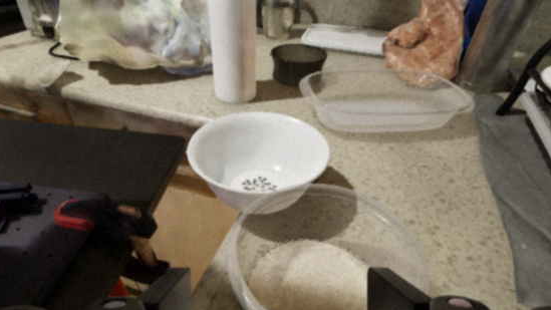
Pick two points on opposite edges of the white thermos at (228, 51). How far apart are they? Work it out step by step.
True size ~ 7.0 cm
Opposite edges: (212, 51), (255, 51)
Size in the image = 255 - 212 = 43 px
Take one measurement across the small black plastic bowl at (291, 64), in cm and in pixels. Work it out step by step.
True size ~ 9.1 cm
Opposite edges: (274, 65), (322, 65)
Size in the image = 322 - 274 = 48 px
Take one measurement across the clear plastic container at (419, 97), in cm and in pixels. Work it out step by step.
True size ~ 24.8 cm
Opposite edges: (306, 100), (473, 100)
Size in the image = 473 - 306 = 167 px
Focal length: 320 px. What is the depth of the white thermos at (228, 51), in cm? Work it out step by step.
Depth = focal length * true size / size in the image = 320 * 7.0 / 43 = 52.1 cm
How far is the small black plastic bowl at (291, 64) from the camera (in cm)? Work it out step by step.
Depth = focal length * true size / size in the image = 320 * 9.1 / 48 = 60.7 cm
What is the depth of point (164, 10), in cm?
55.9
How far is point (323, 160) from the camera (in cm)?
32.4
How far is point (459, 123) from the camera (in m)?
0.515
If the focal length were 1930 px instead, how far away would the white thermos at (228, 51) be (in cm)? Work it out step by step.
Depth = focal length * true size / size in the image = 1930 * 7.0 / 43 = 314.2 cm
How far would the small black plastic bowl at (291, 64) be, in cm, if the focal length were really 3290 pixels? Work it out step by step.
Depth = focal length * true size / size in the image = 3290 * 9.1 / 48 = 623.7 cm
